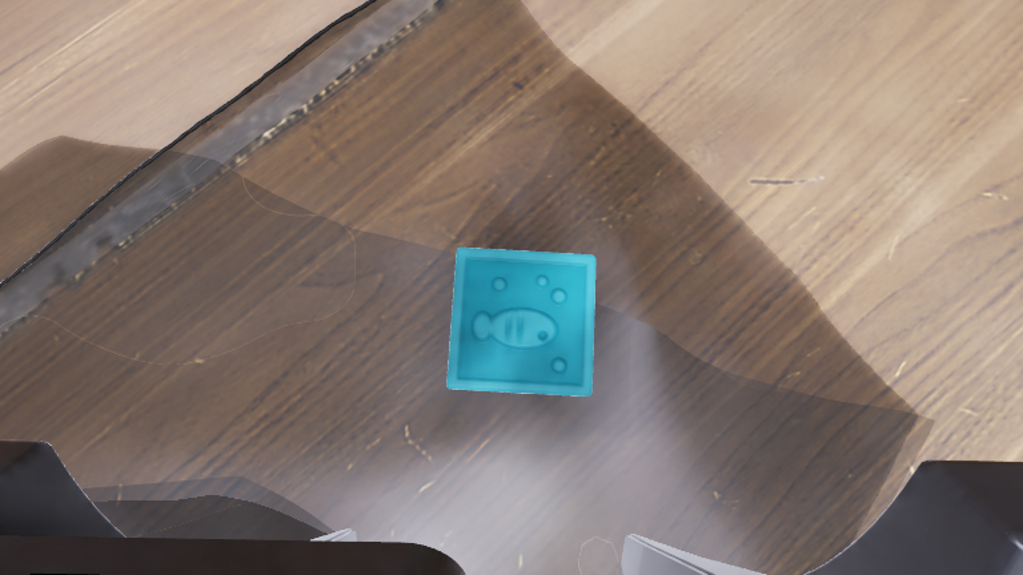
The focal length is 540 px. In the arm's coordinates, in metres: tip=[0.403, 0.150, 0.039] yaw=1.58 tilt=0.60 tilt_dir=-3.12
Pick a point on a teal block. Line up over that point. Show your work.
Teal block: pixel (521, 313)
Going straight down, the gripper lands at: (494, 485)
Gap right in the image ≈ 0.009 m
Gap up in the image ≈ 0.071 m
Image right, in the arm's axes = (cos(yaw), sin(yaw)) = (cos(1.58), sin(1.58)) = (-0.009, 1.000)
Image up, in the arm's axes = (-sin(yaw), cos(yaw)) = (-1.000, -0.009)
Move = gap right × image right + gap up × image up = 0.009 × (-0.009, 1.000) + 0.071 × (-1.000, -0.009) = (-0.071, 0.008) m
Target = tip + move = (0.403, 0.150) + (-0.071, 0.008) = (0.332, 0.158) m
Distance to move = √((-0.071)² + 0.008²) = 0.071 m
Lined up already (within 0.02 m)? 0.071 ≥ 0.02, so no
